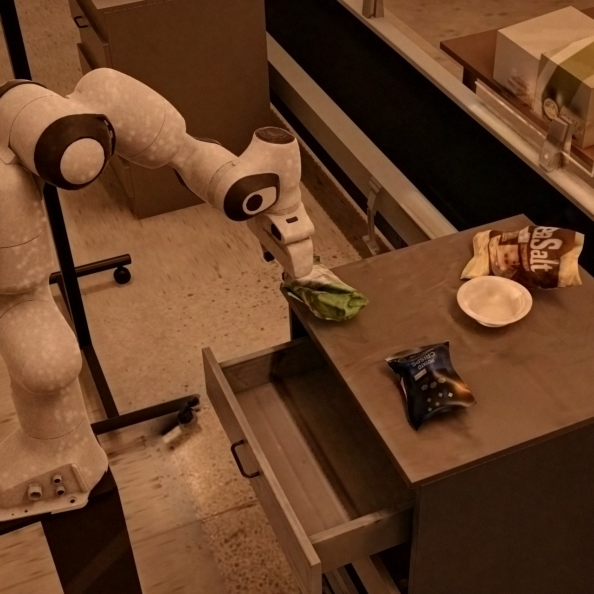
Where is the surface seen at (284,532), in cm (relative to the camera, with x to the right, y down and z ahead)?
(-2.3, 44.8, 184.2)

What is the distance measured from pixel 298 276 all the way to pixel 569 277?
599 millimetres

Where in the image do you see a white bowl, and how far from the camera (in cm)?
(476,297), 203.9 cm

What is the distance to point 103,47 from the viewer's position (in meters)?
3.393

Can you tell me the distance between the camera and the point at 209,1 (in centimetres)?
344.7

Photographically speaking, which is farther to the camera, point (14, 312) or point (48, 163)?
point (14, 312)

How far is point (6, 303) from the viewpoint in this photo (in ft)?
4.857

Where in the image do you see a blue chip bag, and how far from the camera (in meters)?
(431, 375), 1.796 meters

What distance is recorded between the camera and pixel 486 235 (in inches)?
84.09

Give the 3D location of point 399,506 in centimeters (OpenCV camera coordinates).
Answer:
(19.1, 39.3, 181.4)

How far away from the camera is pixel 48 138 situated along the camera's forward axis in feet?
4.189

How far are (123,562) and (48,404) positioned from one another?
0.447 meters

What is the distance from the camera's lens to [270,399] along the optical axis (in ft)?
7.108

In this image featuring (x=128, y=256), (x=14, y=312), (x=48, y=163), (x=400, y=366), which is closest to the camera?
(x=48, y=163)

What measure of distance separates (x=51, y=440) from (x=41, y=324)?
0.253 meters

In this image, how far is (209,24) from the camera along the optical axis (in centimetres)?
350.0

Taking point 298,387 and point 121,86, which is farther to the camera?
point 298,387

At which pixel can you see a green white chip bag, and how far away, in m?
(340, 302), 1.993 m

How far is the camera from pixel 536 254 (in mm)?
2005

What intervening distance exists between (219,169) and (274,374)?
0.687 m
